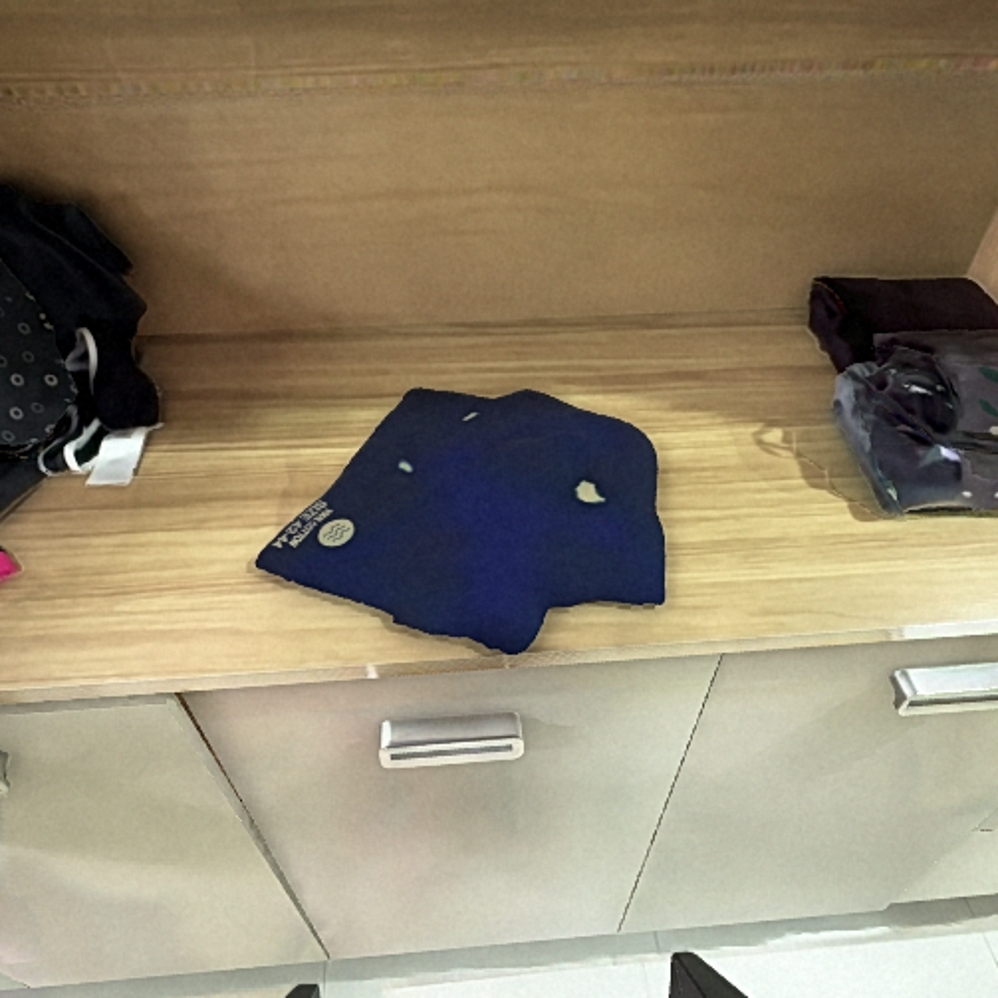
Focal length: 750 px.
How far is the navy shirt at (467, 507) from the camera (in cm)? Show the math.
Actual span ~ 26.9 cm
Edges: (343, 471), (664, 565)
Span in pixels = sqrt((664 - 343)**2 + (565 - 471)**2) = 334 px
Depth = focal length * actual span / span in pixels = 750 * 26.9 / 334 = 60.4 cm
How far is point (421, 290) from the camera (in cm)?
77.6
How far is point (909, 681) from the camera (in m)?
0.582
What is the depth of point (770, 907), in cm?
100.4
